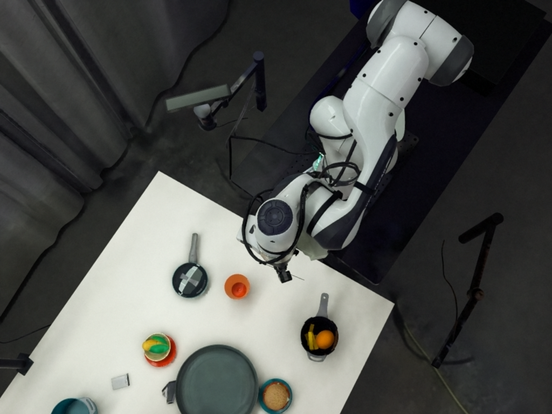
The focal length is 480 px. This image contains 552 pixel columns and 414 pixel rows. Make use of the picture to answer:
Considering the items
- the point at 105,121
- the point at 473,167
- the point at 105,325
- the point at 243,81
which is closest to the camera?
the point at 243,81

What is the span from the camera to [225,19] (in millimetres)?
2772

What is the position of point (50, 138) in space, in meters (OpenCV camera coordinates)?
(-0.877, -0.265, 1.877)

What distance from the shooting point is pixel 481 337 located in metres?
2.25

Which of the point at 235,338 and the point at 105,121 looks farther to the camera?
the point at 105,121

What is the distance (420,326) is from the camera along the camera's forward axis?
2264 mm

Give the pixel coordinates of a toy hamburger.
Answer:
(276, 399)

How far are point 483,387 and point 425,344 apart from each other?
31.0 cm

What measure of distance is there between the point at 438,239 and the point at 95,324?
1.64 m

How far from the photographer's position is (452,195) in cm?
245.5

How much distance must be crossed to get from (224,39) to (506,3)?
152.2 cm

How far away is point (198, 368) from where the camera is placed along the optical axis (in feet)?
4.86

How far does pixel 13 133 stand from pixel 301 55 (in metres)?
1.56

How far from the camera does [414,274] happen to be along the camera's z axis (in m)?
2.34

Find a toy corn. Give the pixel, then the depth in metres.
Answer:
(160,342), 1.471 metres

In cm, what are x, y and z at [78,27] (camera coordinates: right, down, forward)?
(-69.8, -63.3, 170.6)

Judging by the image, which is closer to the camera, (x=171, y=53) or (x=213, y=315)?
(x=213, y=315)

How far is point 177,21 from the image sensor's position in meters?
2.35

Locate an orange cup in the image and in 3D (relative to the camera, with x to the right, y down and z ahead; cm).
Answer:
(240, 284), at (-11.4, 25.1, 155.9)

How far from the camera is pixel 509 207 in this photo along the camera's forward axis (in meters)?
2.44
